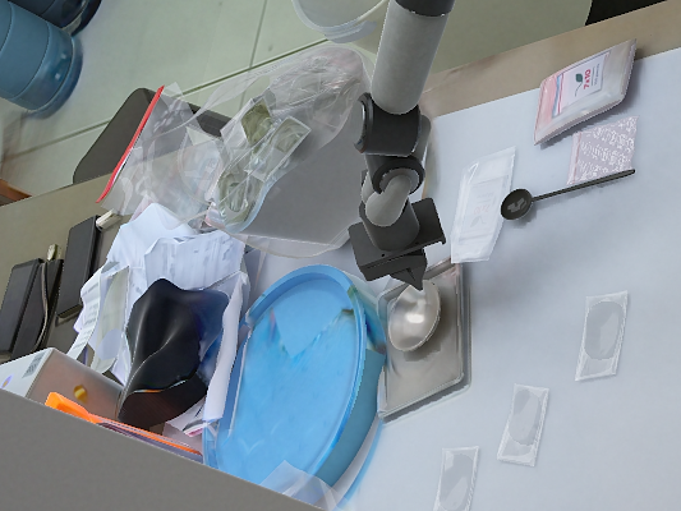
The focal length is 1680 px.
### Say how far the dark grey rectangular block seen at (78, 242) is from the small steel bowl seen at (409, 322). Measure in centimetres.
86 cm

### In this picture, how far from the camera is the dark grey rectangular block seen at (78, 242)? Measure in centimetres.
271 cm

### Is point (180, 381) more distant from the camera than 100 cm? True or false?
true

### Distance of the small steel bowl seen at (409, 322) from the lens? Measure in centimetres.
202 cm

